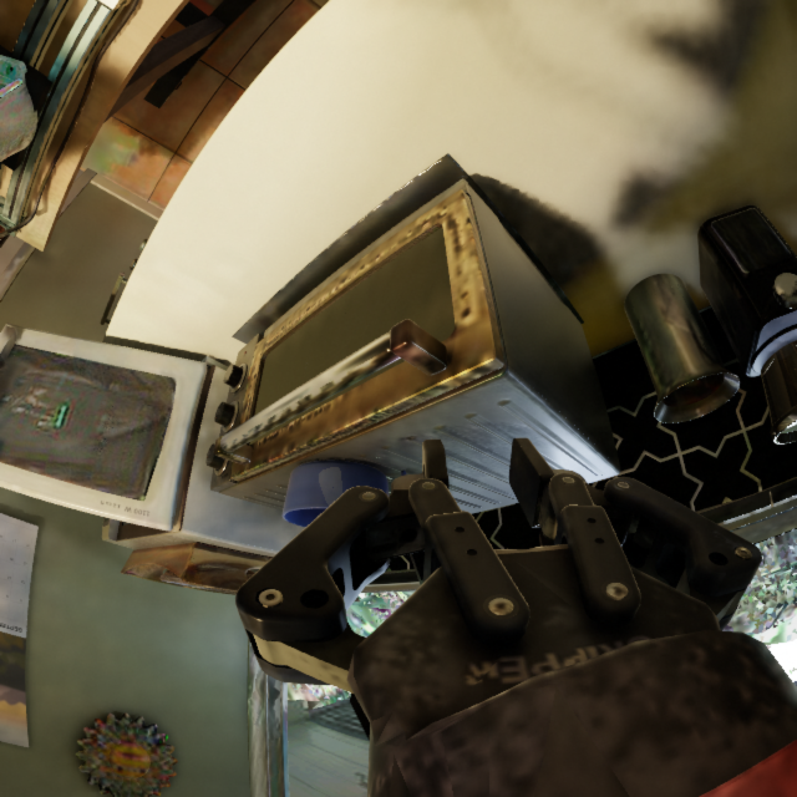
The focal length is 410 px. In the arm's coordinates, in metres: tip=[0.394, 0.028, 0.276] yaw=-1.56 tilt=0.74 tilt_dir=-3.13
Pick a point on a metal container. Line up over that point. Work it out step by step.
Metal container: at (688, 339)
Spot straight below the gripper: (430, 131)
Error right in the picture ~ 0.332 m
Error up in the picture ~ -0.166 m
Picture right, in the arm's axes = (cos(yaw), sin(yaw)) = (cos(-1.56), sin(-1.56)) = (0.011, -1.000)
Picture up, in the arm's axes = (-sin(yaw), cos(yaw)) = (1.000, 0.011)
Move = error right * picture right + error up * picture up = 0.332 * (0.011, -1.000) + (-0.166) * (1.000, 0.011) = (-0.162, -0.334) m
Goal = tip + move = (0.394, 0.028) + (-0.162, -0.334) = (0.232, -0.306) m
Distance to move = sqrt((-0.162)**2 + (-0.334)**2) = 0.371 m
Lined up already (within 0.02 m)? 0.371 >= 0.02, so no
